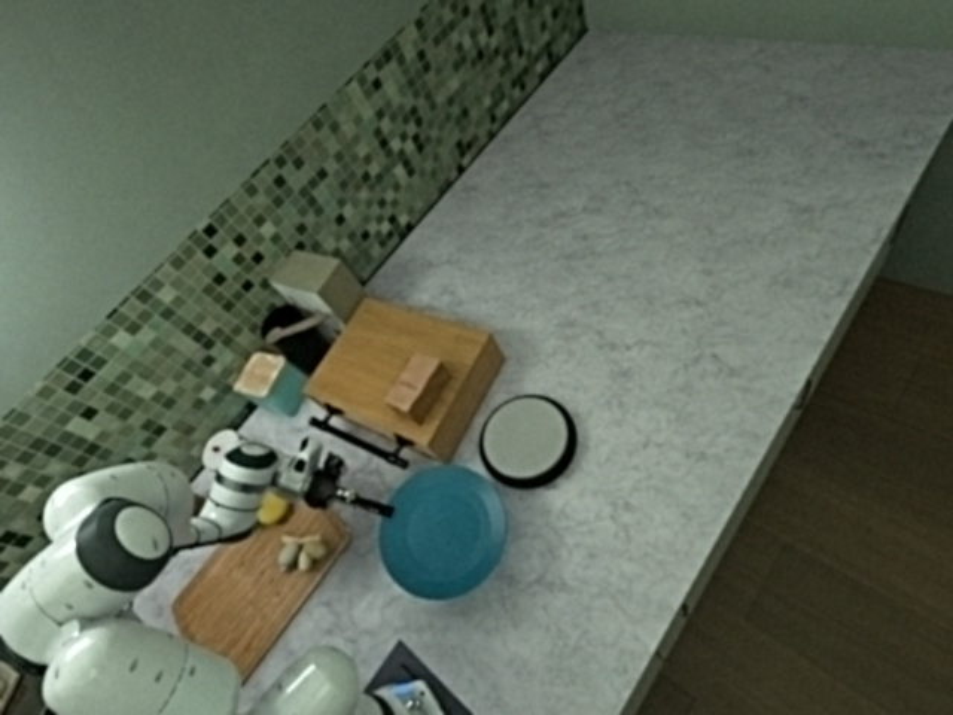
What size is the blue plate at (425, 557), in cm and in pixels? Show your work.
True size ~ 25.6 cm
Edges: (442, 464), (442, 600)
Size in the image = 600 - 464 = 136 px
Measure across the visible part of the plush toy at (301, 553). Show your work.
True size ~ 11.1 cm
Edges: (279, 553), (327, 553)
Size in the image = 327 - 279 = 48 px
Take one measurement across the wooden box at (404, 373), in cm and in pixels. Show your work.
True size ~ 36.3 cm
Edges: (366, 451), (433, 316)
Size in the image = sqrt((433 - 366)**2 + (451 - 316)**2) = 151 px
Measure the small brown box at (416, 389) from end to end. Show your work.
True size ~ 14.7 cm
Edges: (400, 416), (436, 359)
Size in the image = sqrt((436 - 400)**2 + (416 - 359)**2) = 67 px
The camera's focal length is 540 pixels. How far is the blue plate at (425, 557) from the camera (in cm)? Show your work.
Distance from the camera = focal length * true size / size in the image = 540 * 25.6 / 136 = 101.6 cm
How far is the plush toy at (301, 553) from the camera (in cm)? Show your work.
Distance from the camera = focal length * true size / size in the image = 540 * 11.1 / 48 = 124.9 cm
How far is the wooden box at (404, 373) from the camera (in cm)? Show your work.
Distance from the camera = focal length * true size / size in the image = 540 * 36.3 / 151 = 129.8 cm
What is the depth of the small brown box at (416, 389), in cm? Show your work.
Distance from the camera = focal length * true size / size in the image = 540 * 14.7 / 67 = 118.5 cm
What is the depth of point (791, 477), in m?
1.813
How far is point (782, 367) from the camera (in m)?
1.107
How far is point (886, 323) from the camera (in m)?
1.973
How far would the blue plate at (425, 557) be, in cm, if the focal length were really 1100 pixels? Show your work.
Distance from the camera = focal length * true size / size in the image = 1100 * 25.6 / 136 = 207.1 cm
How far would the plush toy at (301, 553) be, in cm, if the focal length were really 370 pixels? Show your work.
Distance from the camera = focal length * true size / size in the image = 370 * 11.1 / 48 = 85.6 cm
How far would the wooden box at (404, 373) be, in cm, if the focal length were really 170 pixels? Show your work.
Distance from the camera = focal length * true size / size in the image = 170 * 36.3 / 151 = 40.9 cm
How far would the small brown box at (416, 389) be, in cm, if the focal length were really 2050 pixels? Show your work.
Distance from the camera = focal length * true size / size in the image = 2050 * 14.7 / 67 = 449.8 cm
